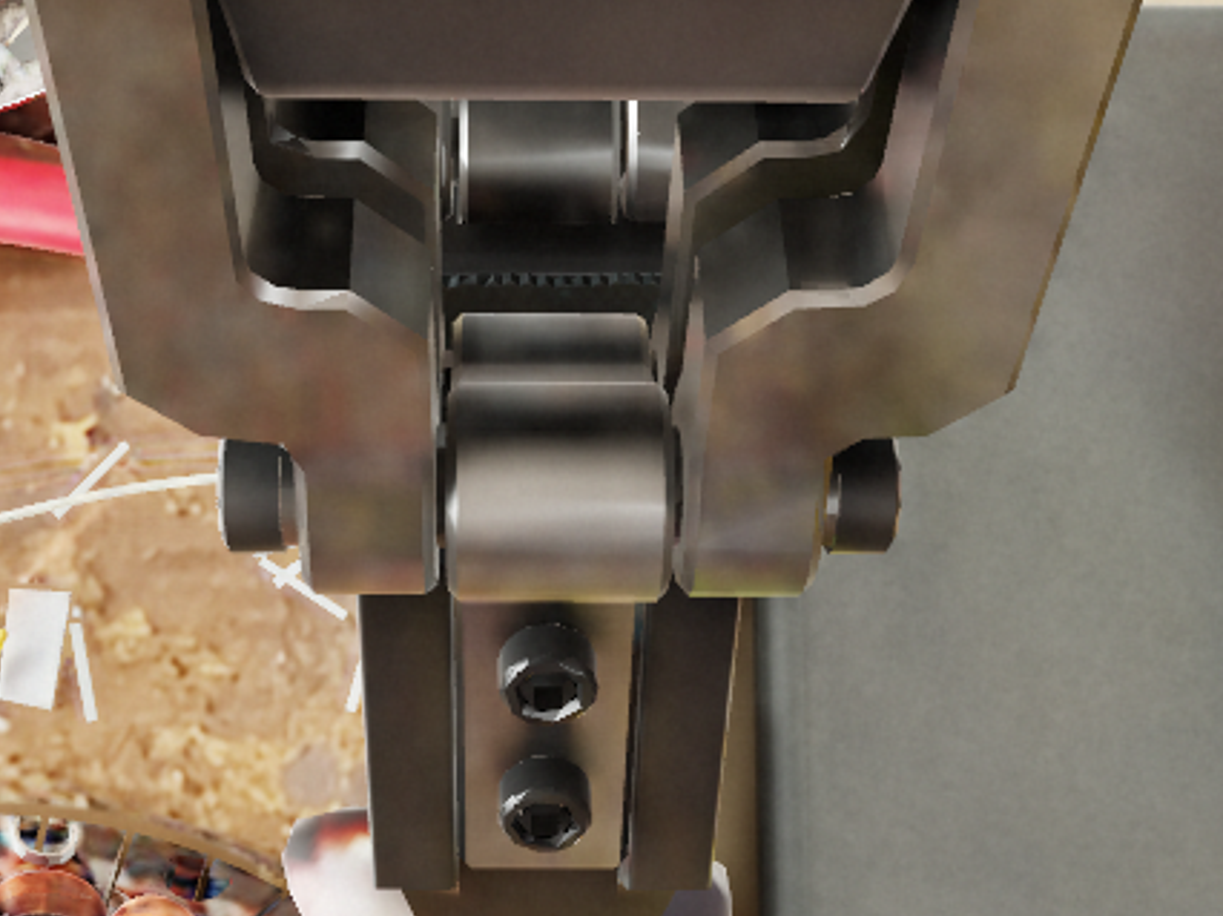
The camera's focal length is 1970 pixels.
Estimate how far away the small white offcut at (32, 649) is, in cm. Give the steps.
True size ~ 2.0 cm
Endpoints: (26, 703), (40, 591)
Size in pixels = sqrt((40 - 26)**2 + (703 - 591)**2) = 113 px
Distance = focal length * true size / size in pixels = 1970 * 2.0 / 113 = 34.9 cm
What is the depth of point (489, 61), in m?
0.07
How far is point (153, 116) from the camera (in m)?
0.07
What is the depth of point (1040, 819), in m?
0.88
